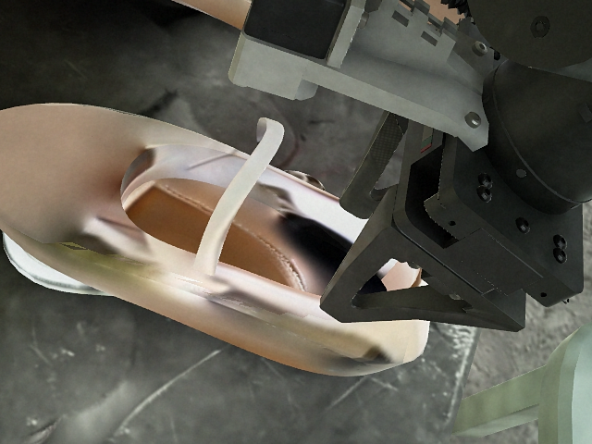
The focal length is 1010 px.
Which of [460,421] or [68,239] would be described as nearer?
[68,239]

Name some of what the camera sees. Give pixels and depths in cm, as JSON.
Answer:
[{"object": "flat shoe", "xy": [253, 292], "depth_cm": 47.0}]

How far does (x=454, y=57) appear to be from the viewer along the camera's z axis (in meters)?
0.345

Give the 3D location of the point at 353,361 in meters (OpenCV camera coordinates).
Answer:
(0.028, 0.067, 0.489)

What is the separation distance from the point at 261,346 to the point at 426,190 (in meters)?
0.182

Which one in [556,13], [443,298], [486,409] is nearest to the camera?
[556,13]

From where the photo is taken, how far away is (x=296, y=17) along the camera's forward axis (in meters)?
0.325

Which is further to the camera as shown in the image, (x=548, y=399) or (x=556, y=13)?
(x=548, y=399)

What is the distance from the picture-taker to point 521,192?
0.343m

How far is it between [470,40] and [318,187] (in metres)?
0.176

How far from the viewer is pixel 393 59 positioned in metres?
0.343

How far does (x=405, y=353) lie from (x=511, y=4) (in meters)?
0.269

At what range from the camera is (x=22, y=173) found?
500mm

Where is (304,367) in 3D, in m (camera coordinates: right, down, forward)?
(0.004, 0.074, 0.511)

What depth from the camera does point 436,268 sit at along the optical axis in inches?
13.65

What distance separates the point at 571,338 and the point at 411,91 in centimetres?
46.5

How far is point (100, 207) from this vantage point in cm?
48.8

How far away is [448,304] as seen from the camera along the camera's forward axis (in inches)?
14.77
